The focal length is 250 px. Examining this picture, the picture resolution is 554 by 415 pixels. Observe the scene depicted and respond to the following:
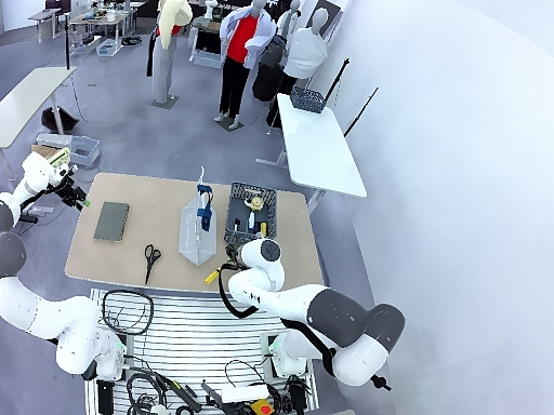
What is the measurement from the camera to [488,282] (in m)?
1.177

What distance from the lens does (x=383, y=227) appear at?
89.90 inches

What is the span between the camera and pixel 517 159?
1.039 meters

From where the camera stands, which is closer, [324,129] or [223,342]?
[223,342]

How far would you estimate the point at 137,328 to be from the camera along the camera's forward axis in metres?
0.908

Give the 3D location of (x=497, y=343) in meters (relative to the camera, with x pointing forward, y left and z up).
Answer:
(0.993, -1.389, -0.856)

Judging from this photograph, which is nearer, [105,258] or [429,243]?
[105,258]

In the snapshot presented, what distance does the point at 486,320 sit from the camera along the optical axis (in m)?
1.123

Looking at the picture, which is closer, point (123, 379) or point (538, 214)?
point (123, 379)

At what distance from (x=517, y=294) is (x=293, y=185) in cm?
239.0

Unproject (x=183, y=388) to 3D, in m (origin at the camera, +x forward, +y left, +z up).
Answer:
(0.819, 0.393, -0.760)

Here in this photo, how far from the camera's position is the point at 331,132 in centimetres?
208.3

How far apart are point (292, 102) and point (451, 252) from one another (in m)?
1.824

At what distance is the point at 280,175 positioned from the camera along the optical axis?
2867 mm

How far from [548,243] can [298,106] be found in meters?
2.166

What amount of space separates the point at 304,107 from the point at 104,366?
229.3 centimetres

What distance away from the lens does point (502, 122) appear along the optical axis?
112.8cm
